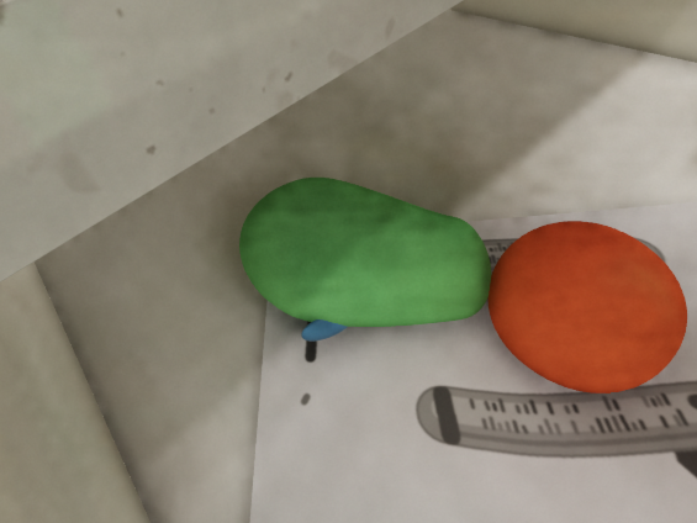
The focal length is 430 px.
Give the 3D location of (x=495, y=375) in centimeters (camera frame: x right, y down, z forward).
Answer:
(4.9, 4.0, 17.3)

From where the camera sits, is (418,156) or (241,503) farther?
(418,156)

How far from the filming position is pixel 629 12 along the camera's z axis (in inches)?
11.42

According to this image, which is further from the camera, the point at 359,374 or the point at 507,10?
the point at 507,10

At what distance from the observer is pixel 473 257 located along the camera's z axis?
161 millimetres

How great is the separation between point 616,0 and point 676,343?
0.808ft

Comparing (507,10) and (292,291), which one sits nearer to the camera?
(292,291)

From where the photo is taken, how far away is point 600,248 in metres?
0.14

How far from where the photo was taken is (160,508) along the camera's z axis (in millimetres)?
150

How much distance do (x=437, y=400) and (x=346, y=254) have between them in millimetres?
62

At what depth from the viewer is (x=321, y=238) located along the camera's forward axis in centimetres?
15.2

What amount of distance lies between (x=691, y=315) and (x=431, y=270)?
9.9cm

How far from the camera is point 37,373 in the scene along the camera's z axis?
0.427 ft

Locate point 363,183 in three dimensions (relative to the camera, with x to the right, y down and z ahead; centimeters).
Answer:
(0.5, -4.5, 24.4)

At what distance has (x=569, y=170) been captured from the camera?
0.24m

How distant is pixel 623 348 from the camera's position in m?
0.14

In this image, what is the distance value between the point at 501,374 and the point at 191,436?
0.385ft
